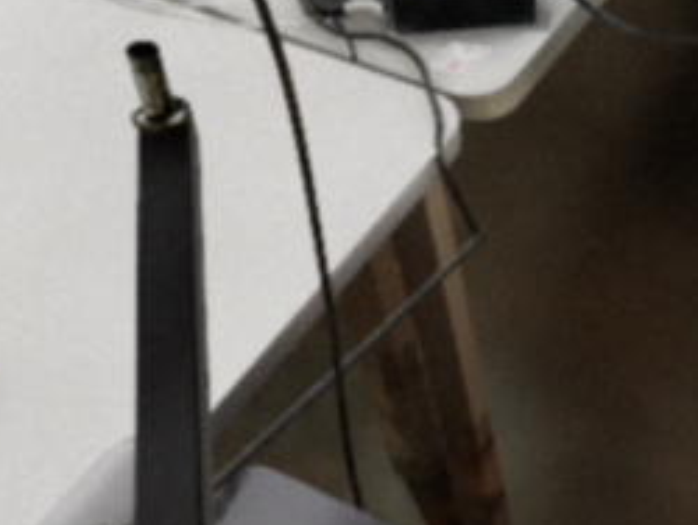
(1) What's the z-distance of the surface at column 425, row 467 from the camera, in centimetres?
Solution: 113.9 centimeters.
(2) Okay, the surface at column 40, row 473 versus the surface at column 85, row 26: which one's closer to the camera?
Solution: The surface at column 40, row 473.
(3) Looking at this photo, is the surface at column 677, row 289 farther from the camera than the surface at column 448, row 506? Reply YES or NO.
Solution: YES.
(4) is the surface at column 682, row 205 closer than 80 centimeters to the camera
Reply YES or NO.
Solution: NO.
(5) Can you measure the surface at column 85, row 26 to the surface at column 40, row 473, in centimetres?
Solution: 41.9 centimeters.
